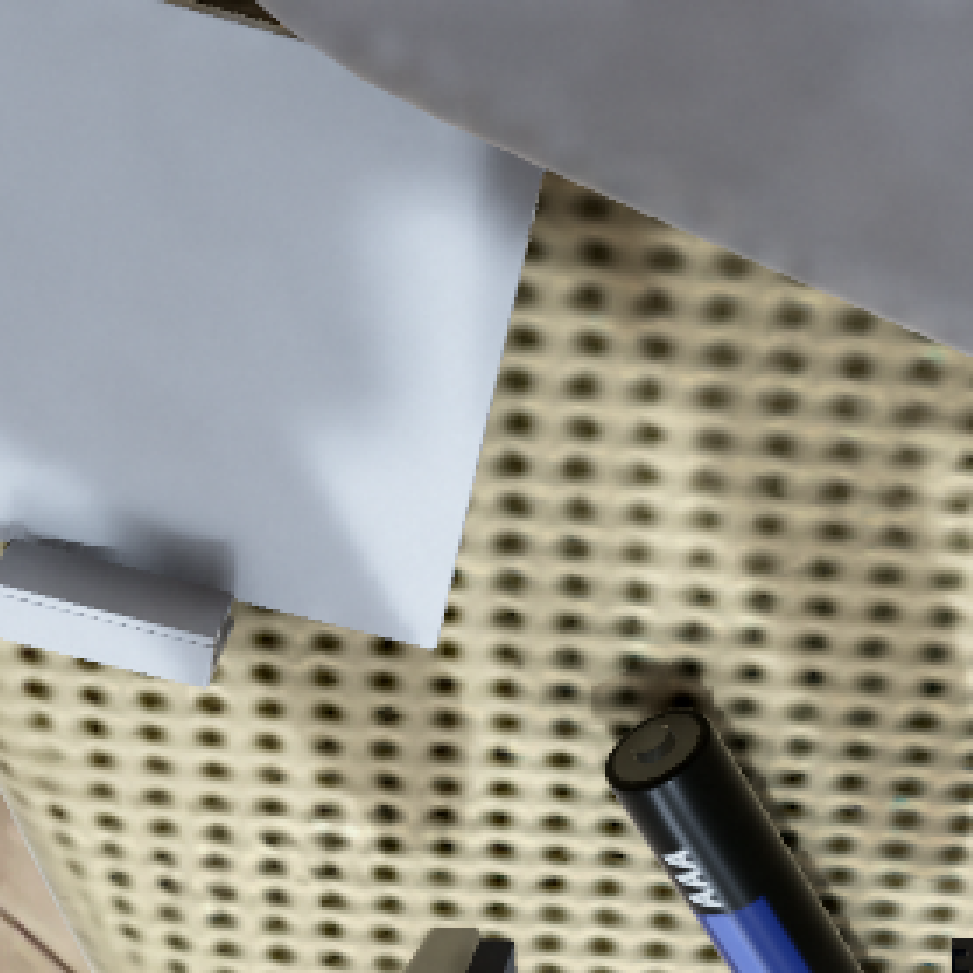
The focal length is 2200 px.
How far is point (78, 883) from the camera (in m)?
0.217
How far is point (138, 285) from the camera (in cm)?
17.0
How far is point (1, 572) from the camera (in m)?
0.182
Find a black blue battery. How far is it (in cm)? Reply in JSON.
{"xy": [761, 883], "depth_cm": 19.7}
